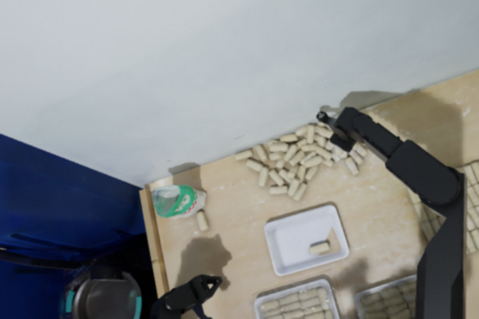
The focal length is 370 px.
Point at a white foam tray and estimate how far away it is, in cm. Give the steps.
Position in the image: (286, 247)
Edges: (269, 250), (342, 229)
Size in pixels = sqrt((342 - 269)^2 + (250 - 229)^2) = 76 px
Real size: about 24.4 cm
Depth = focal length * real size / size in pixels = 370 * 24.4 / 76 = 118.8 cm
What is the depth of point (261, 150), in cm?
129.9
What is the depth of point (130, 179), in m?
1.278
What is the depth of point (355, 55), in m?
0.954
